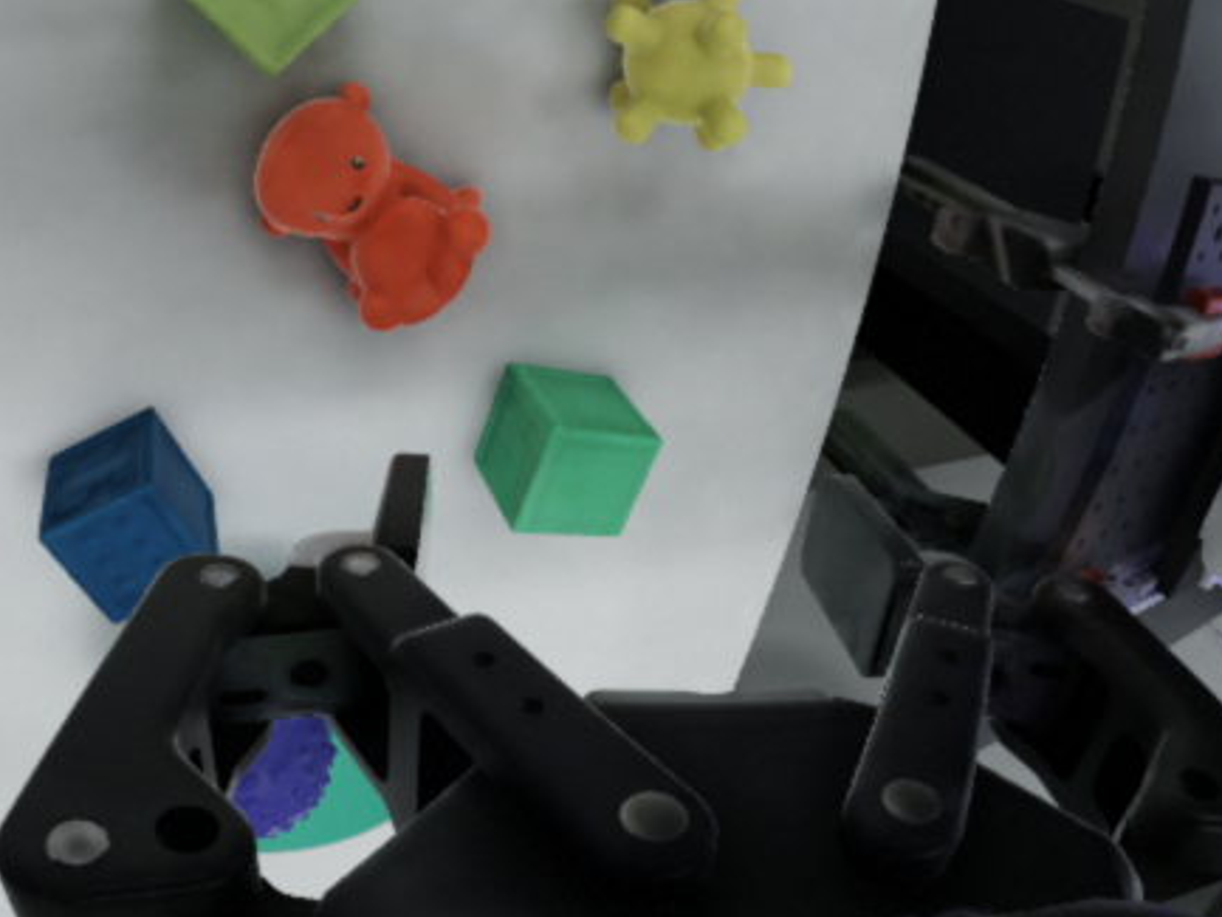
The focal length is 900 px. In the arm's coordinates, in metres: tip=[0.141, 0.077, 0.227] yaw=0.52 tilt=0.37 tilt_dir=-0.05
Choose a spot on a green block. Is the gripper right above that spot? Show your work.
Green block: pixel (557, 438)
Going straight down, the gripper lands at: (407, 184)
Error right in the image ≈ 0.055 m
Error up in the image ≈ -0.096 m
Image right, in the arm's axes = (cos(yaw), sin(yaw)) = (cos(0.52), sin(0.52)) = (0.868, 0.497)
Image up, in the arm's axes = (-sin(yaw), cos(yaw)) = (-0.497, 0.868)
Move = error right × image right + error up × image up = 0.055 × (0.868, 0.497) + (-0.096) × (-0.497, 0.868) = (0.095, -0.056) m
New position = tip + move = (0.141, 0.077) + (0.095, -0.056) = (0.236, 0.021) m
Distance to move = √(0.095² + (-0.056)²) = 0.110 m
Lined up (within 0.02 m)? 0.110 ≥ 0.02, so no
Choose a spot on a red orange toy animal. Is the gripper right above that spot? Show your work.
Red orange toy animal: pixel (328, 145)
Going straight down, the gripper lands at: (407, 184)
Error right in the image ≈ -0.031 m
Error up in the image ≈ 0.020 m
Image right, in the arm's axes = (cos(yaw), sin(yaw)) = (cos(0.52), sin(0.52)) = (0.868, 0.497)
Image up, in the arm's axes = (-sin(yaw), cos(yaw)) = (-0.497, 0.868)
Move = error right × image right + error up × image up = -0.031 × (0.868, 0.497) + 0.020 × (-0.497, 0.868) = (-0.037, 0.002) m
New position = tip + move = (0.141, 0.077) + (-0.037, 0.002) = (0.104, 0.079) m
Distance to move = √((-0.037)² + 0.002²) = 0.037 m
Lined up (within 0.02 m)? 0.037 ≥ 0.02, so no
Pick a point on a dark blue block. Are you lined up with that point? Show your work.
Dark blue block: pixel (131, 506)
Going straight down, the gripper lands at: (407, 184)
Error right in the image ≈ -0.111 m
Error up in the image ≈ -0.106 m
Image right, in the arm's axes = (cos(yaw), sin(yaw)) = (cos(0.52), sin(0.52)) = (0.868, 0.497)
Image up, in the arm's axes = (-sin(yaw), cos(yaw)) = (-0.497, 0.868)
Move = error right × image right + error up × image up = -0.111 × (0.868, 0.497) + (-0.106) × (-0.497, 0.868) = (-0.044, -0.147) m
New position = tip + move = (0.141, 0.077) + (-0.044, -0.147) = (0.097, -0.070) m
Distance to move = √((-0.044)² + (-0.147)²) = 0.153 m
Lined up (within 0.02 m)? 0.153 ≥ 0.02, so no
